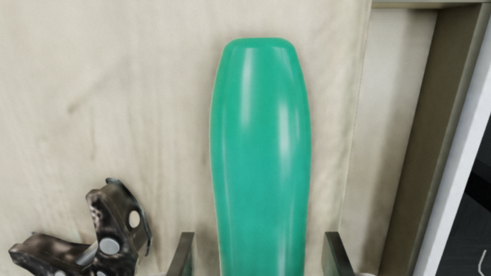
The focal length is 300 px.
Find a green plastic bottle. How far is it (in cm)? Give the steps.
Location: (268, 251)
Endpoints: (213, 195), (308, 195)
Apparent span = 308 - 213 = 95 px
Physical span ≈ 4.3 cm
Distance from the camera = focal length · physical span / apparent span = 300 · 4.3 / 95 = 13.6 cm
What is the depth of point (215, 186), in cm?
13.4
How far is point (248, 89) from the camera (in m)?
0.11
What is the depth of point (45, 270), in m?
0.16
